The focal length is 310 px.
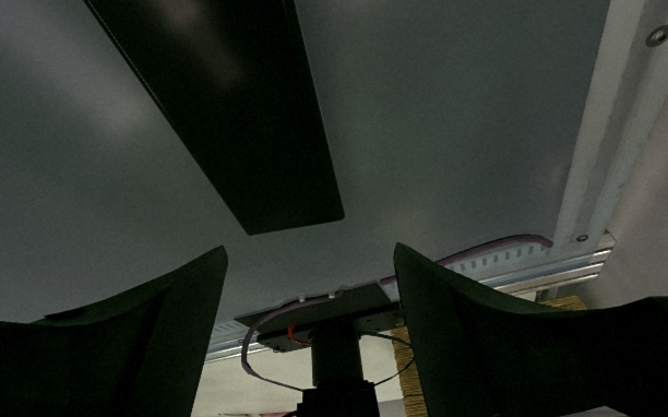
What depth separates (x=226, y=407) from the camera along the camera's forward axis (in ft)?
2.82

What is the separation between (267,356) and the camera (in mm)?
508

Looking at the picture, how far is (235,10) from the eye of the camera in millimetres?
112

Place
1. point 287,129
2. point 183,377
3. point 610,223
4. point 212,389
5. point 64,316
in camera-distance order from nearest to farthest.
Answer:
point 64,316
point 183,377
point 287,129
point 610,223
point 212,389

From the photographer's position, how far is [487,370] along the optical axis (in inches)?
2.98

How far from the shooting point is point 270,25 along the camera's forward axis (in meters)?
0.12

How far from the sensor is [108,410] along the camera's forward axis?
6.8 centimetres

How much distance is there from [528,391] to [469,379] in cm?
2.2

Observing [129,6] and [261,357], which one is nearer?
[129,6]

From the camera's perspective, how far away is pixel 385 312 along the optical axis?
36.2cm

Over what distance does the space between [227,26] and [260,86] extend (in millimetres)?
26

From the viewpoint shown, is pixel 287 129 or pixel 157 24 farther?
pixel 287 129

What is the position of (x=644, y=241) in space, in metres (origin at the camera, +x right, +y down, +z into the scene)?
(0.261, 0.028, 0.261)

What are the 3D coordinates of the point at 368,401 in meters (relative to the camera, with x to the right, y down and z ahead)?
(0.035, 0.198, 0.315)

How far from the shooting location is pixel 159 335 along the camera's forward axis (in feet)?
0.28

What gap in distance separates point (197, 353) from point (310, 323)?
0.29m

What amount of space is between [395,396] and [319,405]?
755 millimetres
